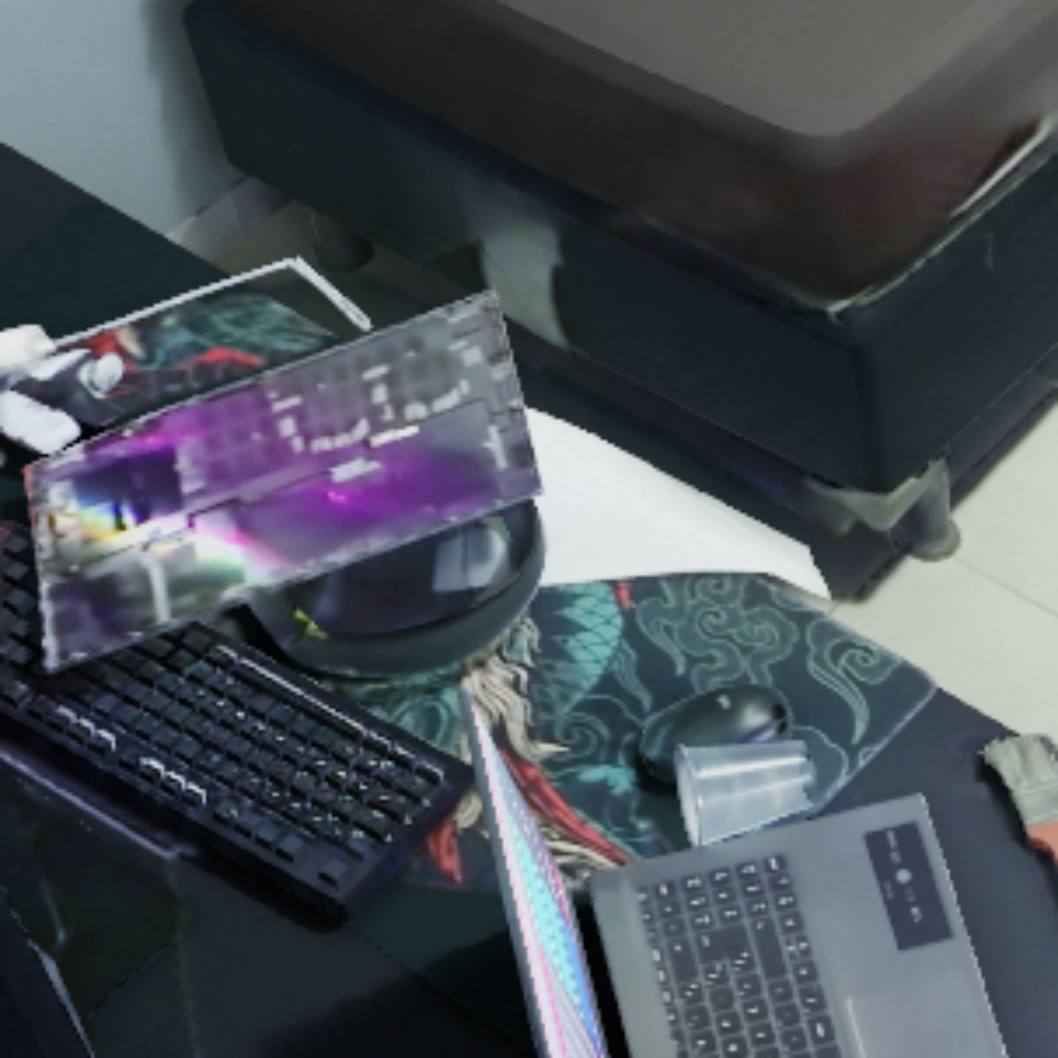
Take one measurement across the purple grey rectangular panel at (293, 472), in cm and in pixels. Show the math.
Physical span ≈ 36.7 cm
Edges: (39, 566), (520, 389)
Span in the image = sqrt((520 - 39)^2 + (566 - 389)^2) = 513 px
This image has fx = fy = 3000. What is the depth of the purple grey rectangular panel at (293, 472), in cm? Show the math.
Depth = focal length * physical span / span in the image = 3000 * 36.7 / 513 = 214.6 cm
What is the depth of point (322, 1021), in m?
1.954
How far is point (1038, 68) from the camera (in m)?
2.890
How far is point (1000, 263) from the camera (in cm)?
297.6
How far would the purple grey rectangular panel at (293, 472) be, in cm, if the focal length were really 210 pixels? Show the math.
Depth = focal length * physical span / span in the image = 210 * 36.7 / 513 = 15.0 cm
